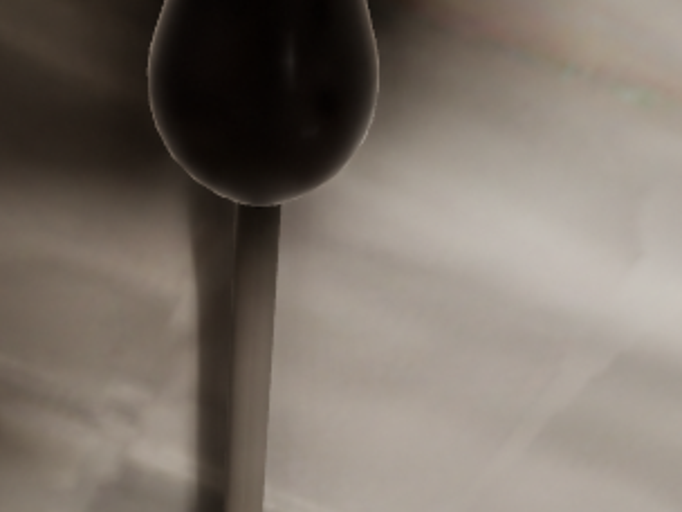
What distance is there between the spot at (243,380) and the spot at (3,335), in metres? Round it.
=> Roughly 0.04 m
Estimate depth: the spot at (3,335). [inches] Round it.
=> Roughly 9 in
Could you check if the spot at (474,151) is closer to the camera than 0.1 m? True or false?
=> False
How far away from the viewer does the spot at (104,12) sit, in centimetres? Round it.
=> Roughly 20 cm
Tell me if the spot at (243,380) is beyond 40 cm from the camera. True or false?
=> False
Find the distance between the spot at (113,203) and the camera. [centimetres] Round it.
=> Roughly 21 cm
